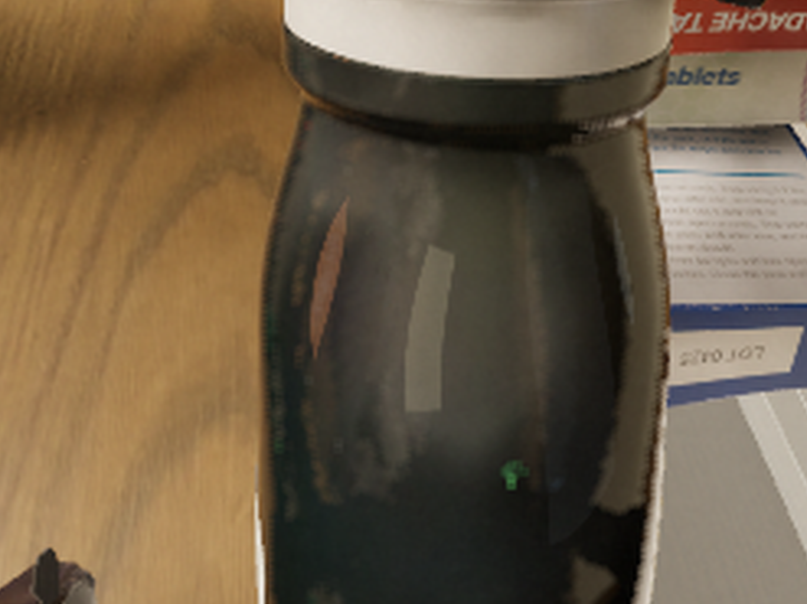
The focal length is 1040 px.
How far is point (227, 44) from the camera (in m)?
0.453
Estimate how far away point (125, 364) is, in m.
0.315
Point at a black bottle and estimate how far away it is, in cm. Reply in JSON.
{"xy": [501, 426], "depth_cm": 6.8}
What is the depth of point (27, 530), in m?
0.269
